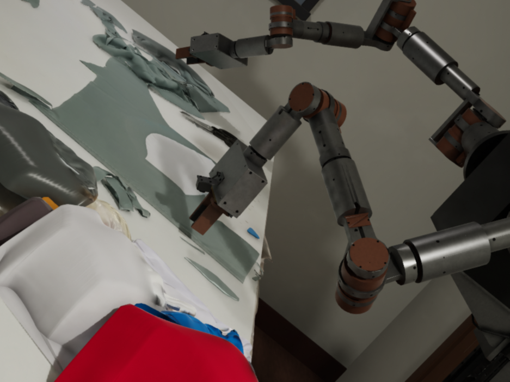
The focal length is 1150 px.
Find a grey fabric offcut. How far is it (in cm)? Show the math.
Pixel: (204, 272)
Edges: (189, 258), (238, 300)
Apparent size = √((238 − 189)² + (300 − 258)²) = 65 px
True size ≈ 11.1 cm
Distance = focal length × true size ÷ apparent size = 1150 × 11.1 ÷ 65 = 196.4 cm
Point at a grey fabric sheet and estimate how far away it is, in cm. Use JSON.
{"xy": [118, 118], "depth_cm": 236.5}
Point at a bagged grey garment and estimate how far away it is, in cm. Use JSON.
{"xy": [48, 161], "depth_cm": 159.4}
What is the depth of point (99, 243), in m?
1.437
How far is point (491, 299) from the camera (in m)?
2.346
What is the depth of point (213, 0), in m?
4.438
